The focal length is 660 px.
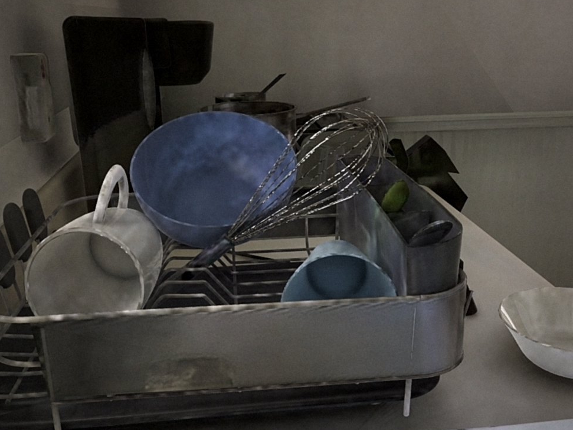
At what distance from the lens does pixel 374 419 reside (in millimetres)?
515

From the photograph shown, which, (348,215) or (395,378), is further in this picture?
(348,215)

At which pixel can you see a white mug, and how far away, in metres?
(97, 256), 0.644 metres

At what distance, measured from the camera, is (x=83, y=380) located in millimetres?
444

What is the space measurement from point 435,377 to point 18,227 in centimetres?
40.5

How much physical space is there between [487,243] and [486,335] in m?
0.286

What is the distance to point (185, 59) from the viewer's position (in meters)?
0.910

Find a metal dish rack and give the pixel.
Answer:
(159, 362)

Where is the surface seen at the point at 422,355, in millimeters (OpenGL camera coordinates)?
(97, -99, -463)

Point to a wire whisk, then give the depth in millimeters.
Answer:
(225, 239), 605 millimeters

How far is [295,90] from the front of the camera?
1.973m

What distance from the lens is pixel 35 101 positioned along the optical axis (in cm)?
83.9

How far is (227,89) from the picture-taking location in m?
1.954

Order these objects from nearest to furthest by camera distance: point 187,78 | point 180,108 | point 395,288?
point 395,288
point 187,78
point 180,108

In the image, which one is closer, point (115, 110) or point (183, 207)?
point (183, 207)

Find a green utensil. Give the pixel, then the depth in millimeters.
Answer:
[398,199], 527 millimeters

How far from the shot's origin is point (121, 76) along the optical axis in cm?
87.7

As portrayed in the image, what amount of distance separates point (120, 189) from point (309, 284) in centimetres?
19.3

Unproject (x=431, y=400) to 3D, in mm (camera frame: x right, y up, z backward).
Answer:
(120, -153, -538)

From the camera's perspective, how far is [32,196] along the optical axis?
684 millimetres

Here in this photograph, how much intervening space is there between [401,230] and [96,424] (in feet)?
0.920
